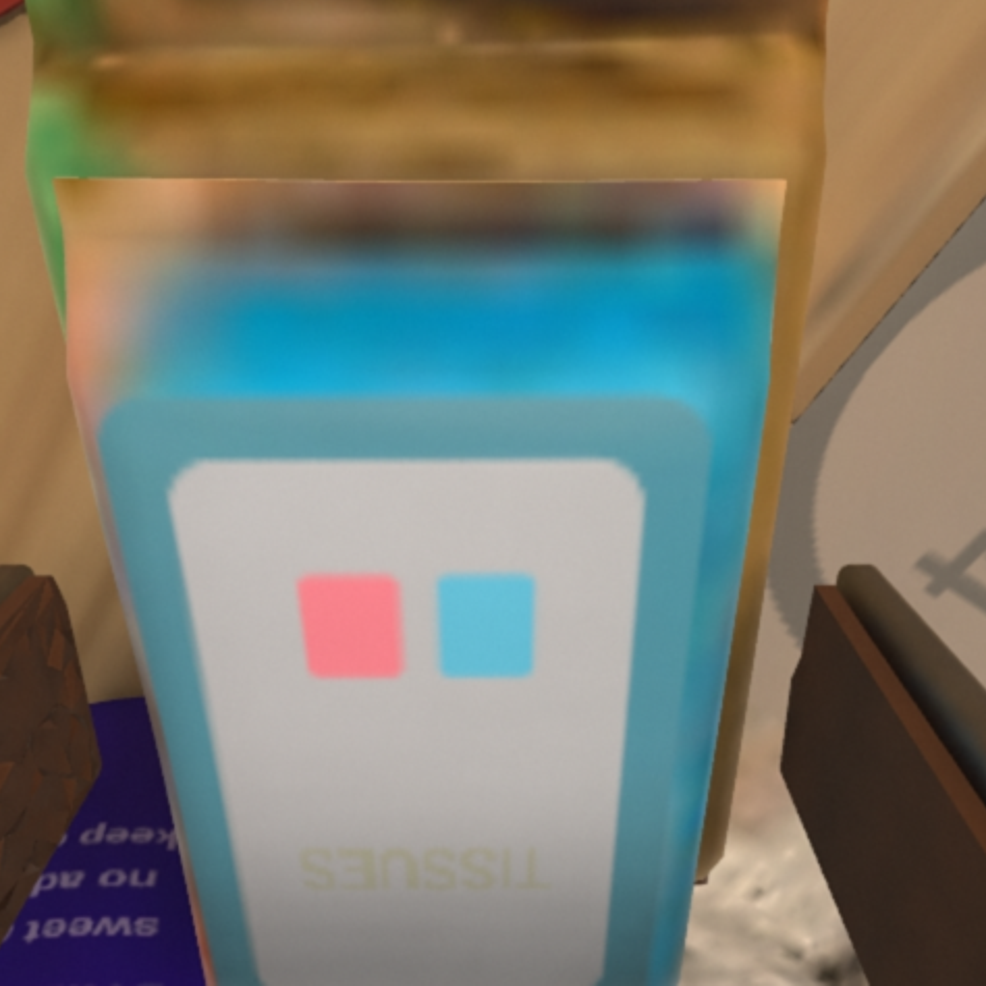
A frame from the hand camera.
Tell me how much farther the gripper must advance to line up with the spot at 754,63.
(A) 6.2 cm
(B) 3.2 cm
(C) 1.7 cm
C
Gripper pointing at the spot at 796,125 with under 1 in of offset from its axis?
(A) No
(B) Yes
A
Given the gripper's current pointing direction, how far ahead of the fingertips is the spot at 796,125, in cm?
1.1 cm
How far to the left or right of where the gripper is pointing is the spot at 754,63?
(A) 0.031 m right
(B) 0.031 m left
A
